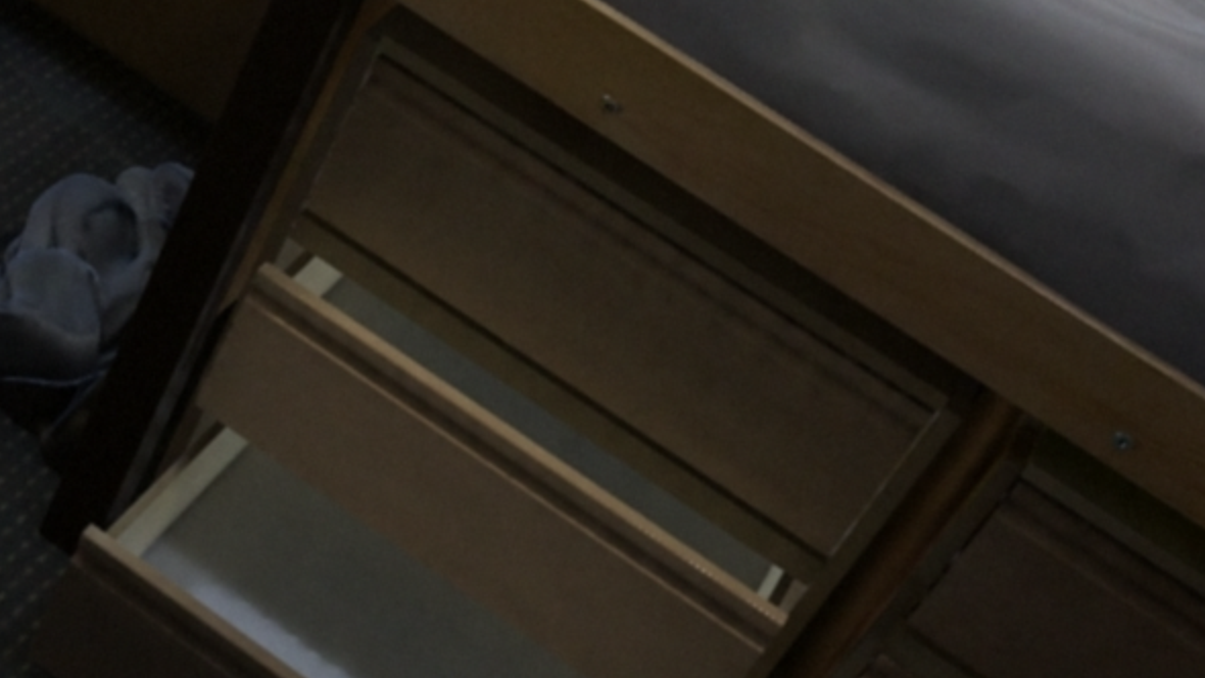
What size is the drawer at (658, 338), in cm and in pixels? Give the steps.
Real size ≈ 60.8 cm
Edges: (340, 132), (881, 483)
Size in pixels = √((881 - 340)² + (483 - 132)²) = 645 px
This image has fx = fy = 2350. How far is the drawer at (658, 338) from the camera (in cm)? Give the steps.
Distance = focal length × real size / size in pixels = 2350 × 60.8 / 645 = 221.5 cm
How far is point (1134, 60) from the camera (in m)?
1.84
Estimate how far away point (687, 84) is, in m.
2.02
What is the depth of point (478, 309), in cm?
231.9
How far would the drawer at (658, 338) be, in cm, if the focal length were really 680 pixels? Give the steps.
Distance = focal length × real size / size in pixels = 680 × 60.8 / 645 = 64.1 cm
